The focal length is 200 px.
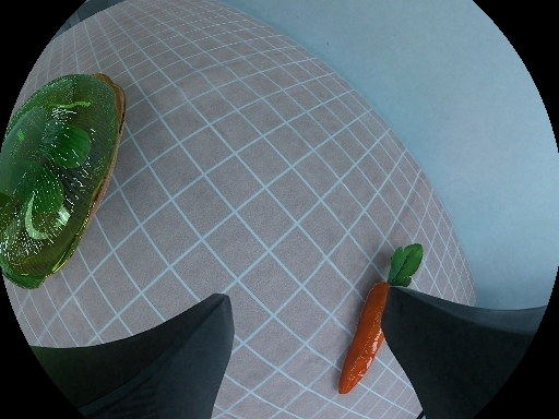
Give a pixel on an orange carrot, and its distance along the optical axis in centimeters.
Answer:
(363, 340), 16.0 centimeters

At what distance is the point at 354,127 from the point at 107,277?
1.157 ft

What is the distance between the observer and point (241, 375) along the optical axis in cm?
13.7

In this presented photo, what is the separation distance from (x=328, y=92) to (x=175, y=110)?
0.732 feet

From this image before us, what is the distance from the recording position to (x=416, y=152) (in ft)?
0.941

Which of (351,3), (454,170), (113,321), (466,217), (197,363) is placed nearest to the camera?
(197,363)

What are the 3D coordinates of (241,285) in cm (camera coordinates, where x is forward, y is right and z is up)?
(16.2, -3.3, -6.7)

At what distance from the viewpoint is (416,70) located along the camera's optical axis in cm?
19.2

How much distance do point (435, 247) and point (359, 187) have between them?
0.188m

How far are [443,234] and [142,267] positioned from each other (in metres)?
0.444

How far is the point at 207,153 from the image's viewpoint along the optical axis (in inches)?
7.26

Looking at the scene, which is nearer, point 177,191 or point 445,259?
point 177,191

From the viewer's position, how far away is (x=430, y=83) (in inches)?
7.44

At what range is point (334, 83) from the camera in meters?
0.277

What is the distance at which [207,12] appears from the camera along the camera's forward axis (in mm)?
263

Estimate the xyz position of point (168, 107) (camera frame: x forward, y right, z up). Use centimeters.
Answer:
(18.3, -13.0, 12.0)

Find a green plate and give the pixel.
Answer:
(78, 146)

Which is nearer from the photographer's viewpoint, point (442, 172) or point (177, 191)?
point (177, 191)

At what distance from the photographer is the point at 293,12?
24.3 centimetres
